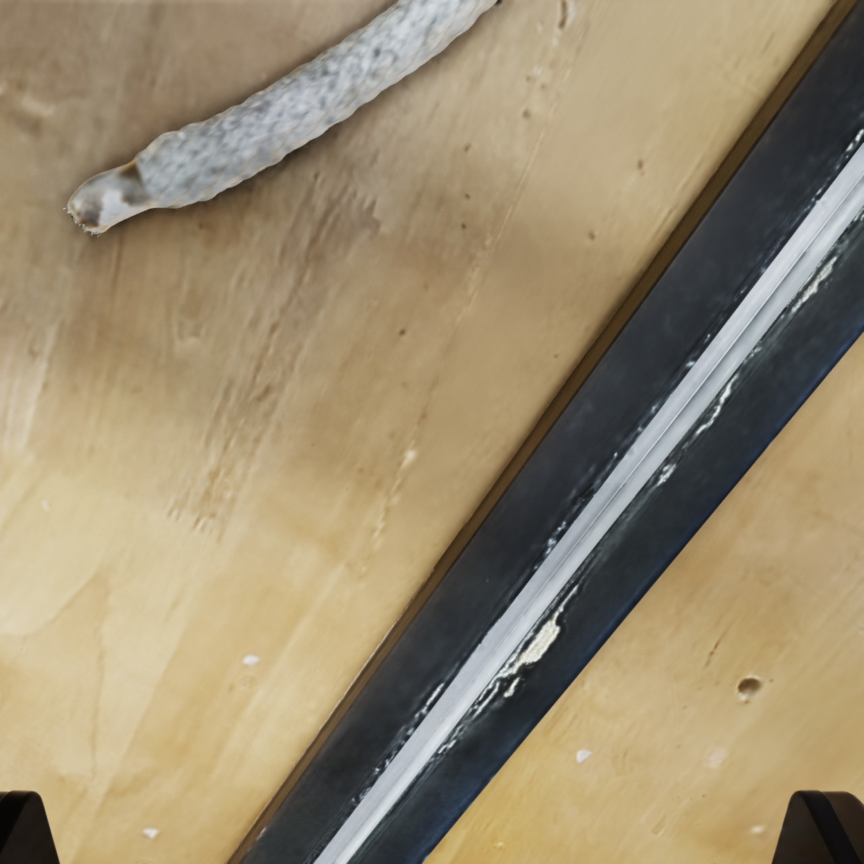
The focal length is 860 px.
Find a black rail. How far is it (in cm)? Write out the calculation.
Position in the image: (563, 520)
Edge pixels: (534, 425), (692, 537)
Span in pixels = sqrt((692 - 534)^2 + (537 - 425)^2) = 194 px
True span ≈ 7.0 cm
Depth = focal length * true span / span in pixels = 860 * 7.0 / 194 = 31.0 cm
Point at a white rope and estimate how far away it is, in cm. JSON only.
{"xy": [346, 73], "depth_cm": 23.7}
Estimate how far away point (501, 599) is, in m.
0.316
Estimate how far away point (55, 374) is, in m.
0.287
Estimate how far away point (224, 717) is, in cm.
35.1
